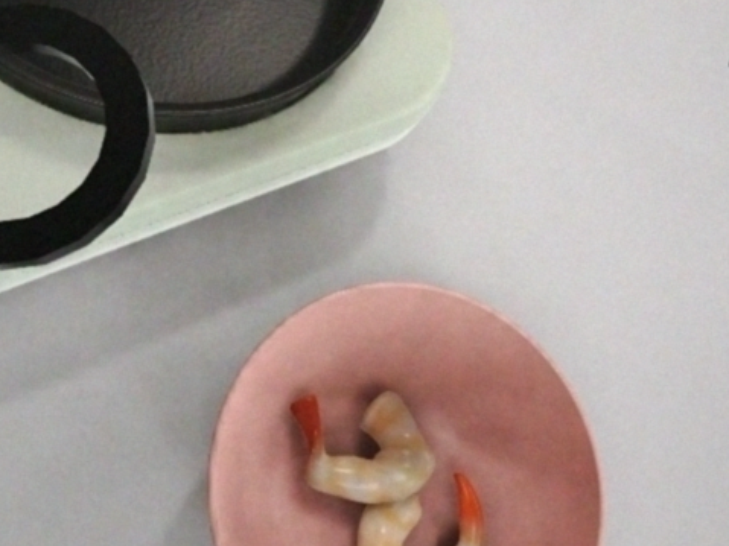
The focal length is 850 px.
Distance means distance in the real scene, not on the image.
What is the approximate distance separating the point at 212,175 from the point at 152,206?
21 mm

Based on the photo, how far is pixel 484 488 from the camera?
1.029 ft

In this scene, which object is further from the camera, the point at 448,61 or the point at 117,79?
the point at 448,61

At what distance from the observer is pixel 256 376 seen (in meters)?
0.276

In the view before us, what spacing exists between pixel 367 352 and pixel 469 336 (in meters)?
0.038

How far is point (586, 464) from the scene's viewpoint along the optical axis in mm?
286

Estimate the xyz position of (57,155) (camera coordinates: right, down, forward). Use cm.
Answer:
(-9.3, -3.6, 26.2)

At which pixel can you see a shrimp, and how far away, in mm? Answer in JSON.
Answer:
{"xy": [408, 470], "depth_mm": 292}

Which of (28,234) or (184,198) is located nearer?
(28,234)

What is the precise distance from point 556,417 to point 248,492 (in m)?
0.109

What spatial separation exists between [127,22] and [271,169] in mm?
73

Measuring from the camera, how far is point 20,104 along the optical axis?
0.264m

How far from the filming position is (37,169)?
25.9 centimetres

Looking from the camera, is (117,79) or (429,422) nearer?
(117,79)

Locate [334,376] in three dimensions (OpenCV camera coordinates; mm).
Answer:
(-11, 38, 309)

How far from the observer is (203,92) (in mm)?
296

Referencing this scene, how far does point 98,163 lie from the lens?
0.019 metres

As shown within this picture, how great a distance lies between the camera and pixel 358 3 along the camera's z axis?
0.305 metres
